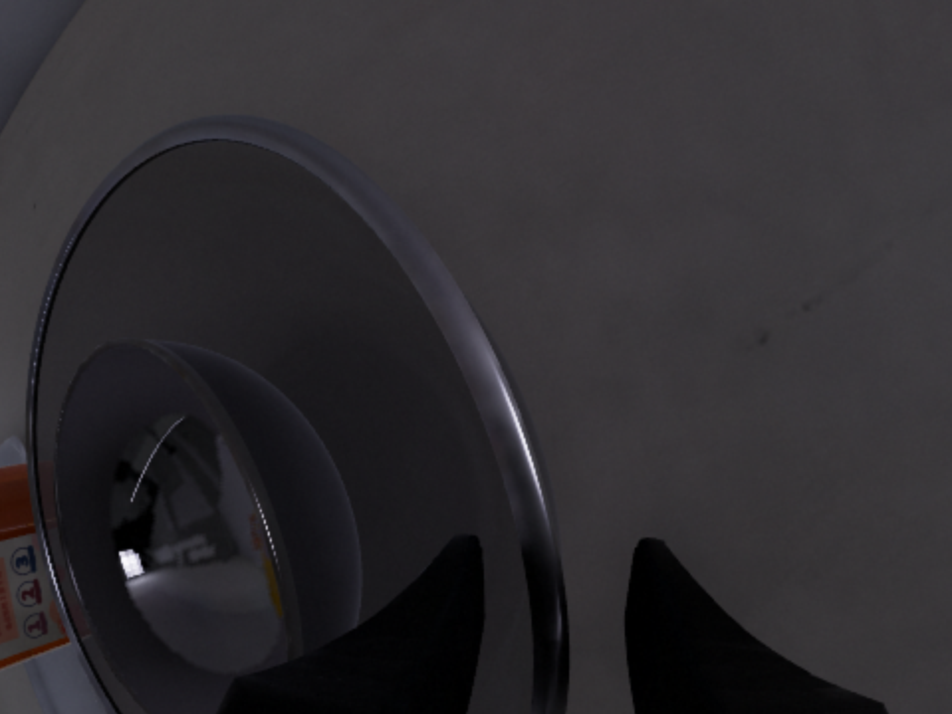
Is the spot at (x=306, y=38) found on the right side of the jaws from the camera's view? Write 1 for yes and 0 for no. 0
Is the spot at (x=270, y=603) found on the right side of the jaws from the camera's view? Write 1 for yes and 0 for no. 0
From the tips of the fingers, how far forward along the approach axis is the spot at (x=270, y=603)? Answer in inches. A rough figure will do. 2 inches.
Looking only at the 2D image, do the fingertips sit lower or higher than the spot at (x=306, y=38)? Lower.
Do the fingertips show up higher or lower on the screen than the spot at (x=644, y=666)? Higher.
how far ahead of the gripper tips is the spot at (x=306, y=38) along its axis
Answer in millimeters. 132 millimeters.
